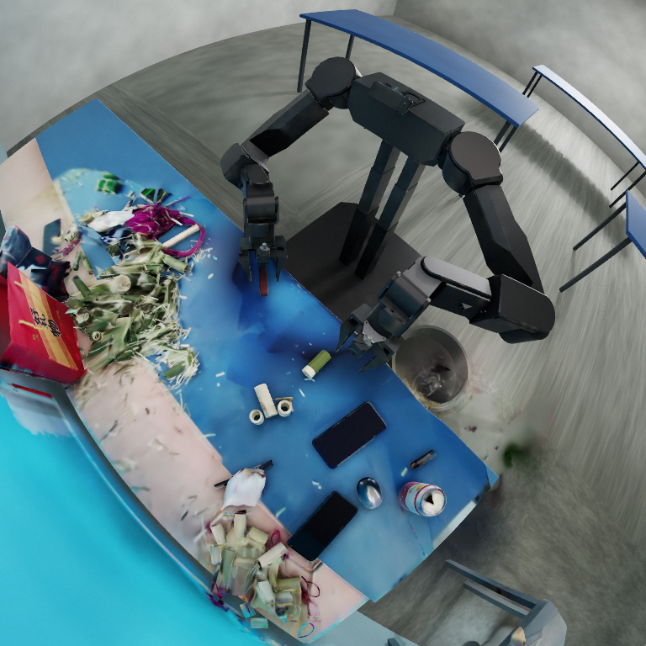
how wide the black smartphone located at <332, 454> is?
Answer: Something like 76 mm.
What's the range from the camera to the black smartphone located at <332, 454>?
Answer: 637 mm or so.
